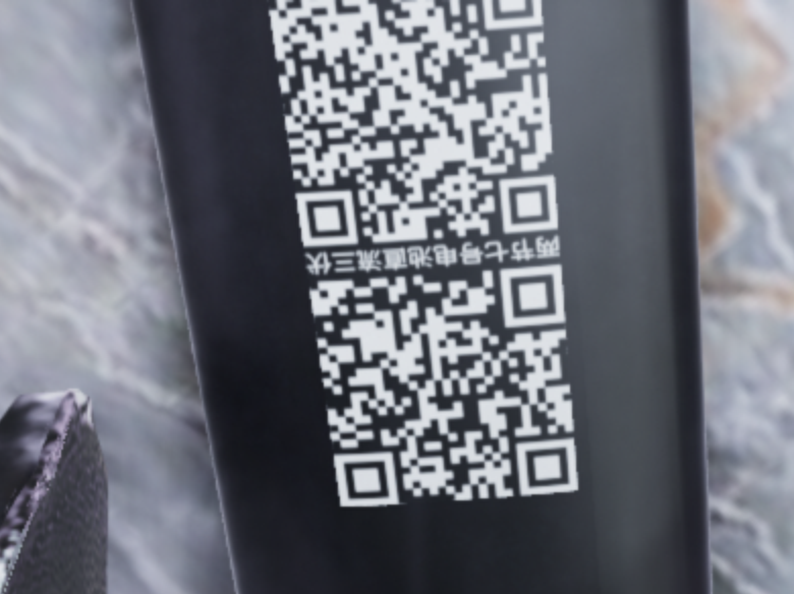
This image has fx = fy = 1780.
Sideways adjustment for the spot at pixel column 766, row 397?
The lateral shift required before the jaws line up with the spot at pixel column 766, row 397 is 1.8 cm right.
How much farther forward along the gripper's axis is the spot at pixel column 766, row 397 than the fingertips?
In the pointing direction, the distance still to close between the jaws and the spot at pixel column 766, row 397 is 1.6 cm.
